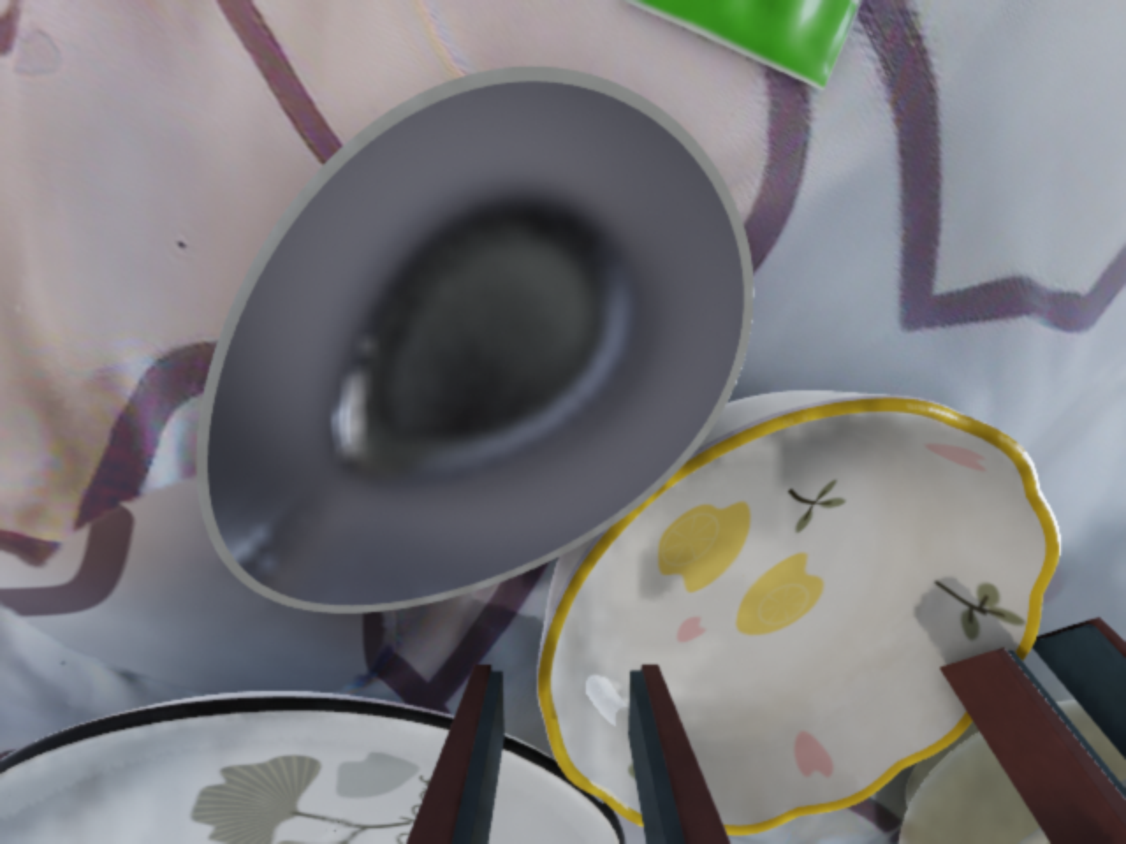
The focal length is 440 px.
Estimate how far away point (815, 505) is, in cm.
14.8
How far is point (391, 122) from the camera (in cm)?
6.7
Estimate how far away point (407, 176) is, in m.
0.083
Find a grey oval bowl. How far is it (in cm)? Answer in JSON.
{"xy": [363, 377], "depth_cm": 12.0}
